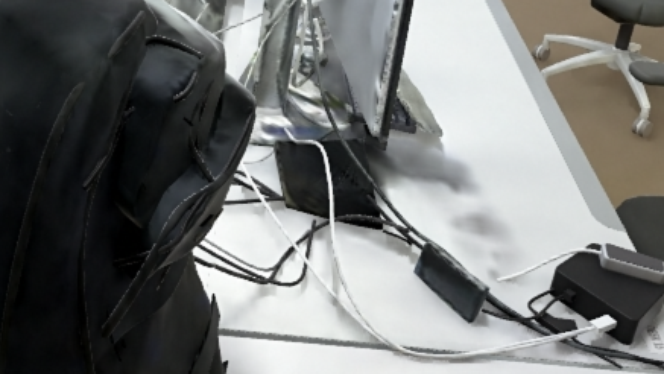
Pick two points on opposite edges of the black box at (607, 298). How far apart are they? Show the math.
Physical size ≈ 13.4 cm
Edge pixels: (553, 275), (654, 318)
Size in the image = √((654 - 553)² + (318 - 275)²) = 110 px
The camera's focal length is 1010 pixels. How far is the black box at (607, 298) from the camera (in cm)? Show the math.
Depth = focal length × physical size / size in the image = 1010 × 13.4 / 110 = 123.0 cm
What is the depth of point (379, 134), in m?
1.44
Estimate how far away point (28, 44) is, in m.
0.72
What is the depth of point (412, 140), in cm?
164.6
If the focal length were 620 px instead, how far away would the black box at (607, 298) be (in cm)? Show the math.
Depth = focal length × physical size / size in the image = 620 × 13.4 / 110 = 75.5 cm
